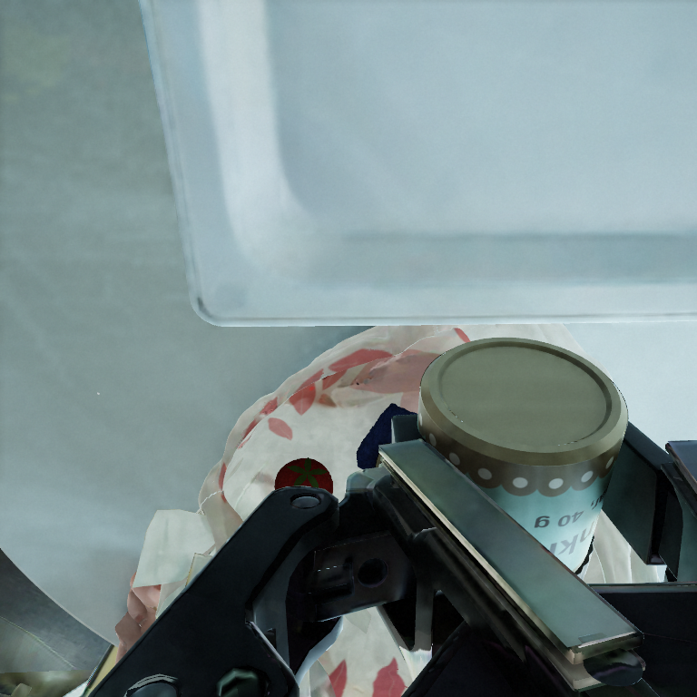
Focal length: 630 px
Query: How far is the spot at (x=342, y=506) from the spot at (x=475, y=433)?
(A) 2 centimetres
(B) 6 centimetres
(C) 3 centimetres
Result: (C) 3 centimetres
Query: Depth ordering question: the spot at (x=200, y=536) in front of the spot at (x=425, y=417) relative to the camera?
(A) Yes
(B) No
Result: (B) No
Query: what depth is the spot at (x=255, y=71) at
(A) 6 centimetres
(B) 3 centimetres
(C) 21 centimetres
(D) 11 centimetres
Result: (C) 21 centimetres
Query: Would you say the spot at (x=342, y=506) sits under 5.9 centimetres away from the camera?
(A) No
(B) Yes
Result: (A) No
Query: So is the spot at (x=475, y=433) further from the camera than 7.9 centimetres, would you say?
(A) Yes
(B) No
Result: (A) Yes
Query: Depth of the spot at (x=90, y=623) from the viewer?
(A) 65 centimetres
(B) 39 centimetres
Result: (A) 65 centimetres
